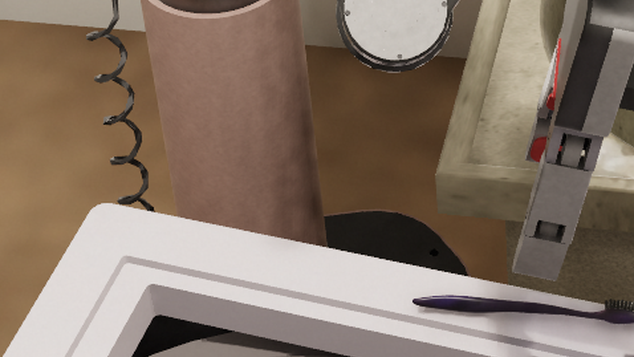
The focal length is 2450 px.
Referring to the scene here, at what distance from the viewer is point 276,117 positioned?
2.45 m

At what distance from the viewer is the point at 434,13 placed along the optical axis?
1.66 meters

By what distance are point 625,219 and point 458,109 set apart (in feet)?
0.62

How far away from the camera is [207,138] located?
245.6 centimetres

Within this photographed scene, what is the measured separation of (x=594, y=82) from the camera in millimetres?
1735

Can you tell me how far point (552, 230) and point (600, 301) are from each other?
0.42m

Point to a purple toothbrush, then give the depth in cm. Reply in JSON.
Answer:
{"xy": [628, 313], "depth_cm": 198.6}

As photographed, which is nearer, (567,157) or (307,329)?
(567,157)

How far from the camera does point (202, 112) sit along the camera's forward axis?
243.2cm

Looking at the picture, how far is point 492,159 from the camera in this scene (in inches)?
86.84

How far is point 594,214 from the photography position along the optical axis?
7.131 ft

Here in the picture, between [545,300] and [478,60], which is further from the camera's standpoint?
[478,60]

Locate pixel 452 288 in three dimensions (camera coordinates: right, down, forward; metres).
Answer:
(0.113, 0.092, 2.042)

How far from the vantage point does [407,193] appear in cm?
335.0

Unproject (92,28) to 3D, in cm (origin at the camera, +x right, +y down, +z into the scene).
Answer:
(-33.6, -22.4, 366.1)

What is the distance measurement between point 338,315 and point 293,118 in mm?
469

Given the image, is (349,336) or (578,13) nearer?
(578,13)

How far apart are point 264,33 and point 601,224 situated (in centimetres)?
40.3
